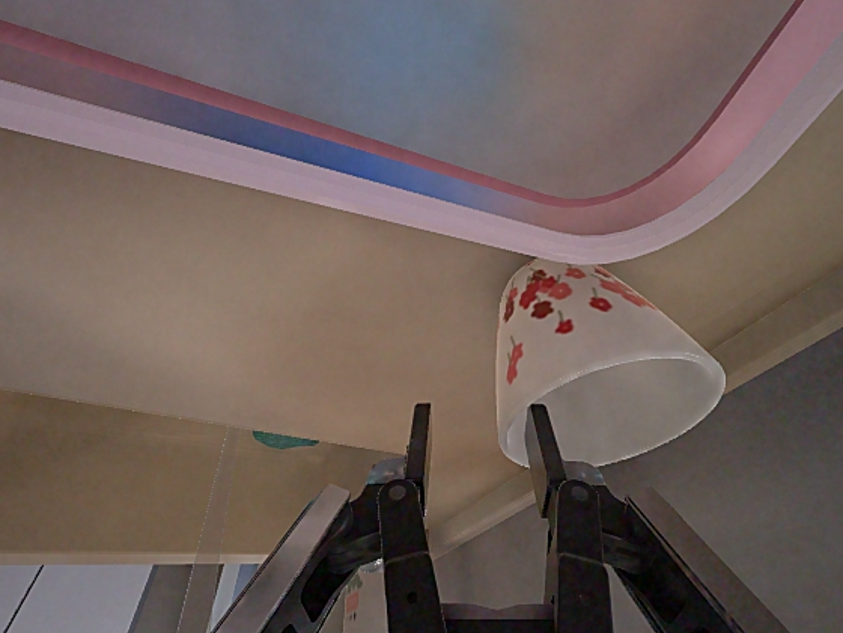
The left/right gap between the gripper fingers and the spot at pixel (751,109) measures 3.0 in right.
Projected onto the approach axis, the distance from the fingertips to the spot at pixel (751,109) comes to 0.5 in.
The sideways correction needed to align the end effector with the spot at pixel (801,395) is 8.5 in right.
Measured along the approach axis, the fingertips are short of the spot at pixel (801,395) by 2.7 in.
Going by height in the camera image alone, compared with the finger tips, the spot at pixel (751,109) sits higher.
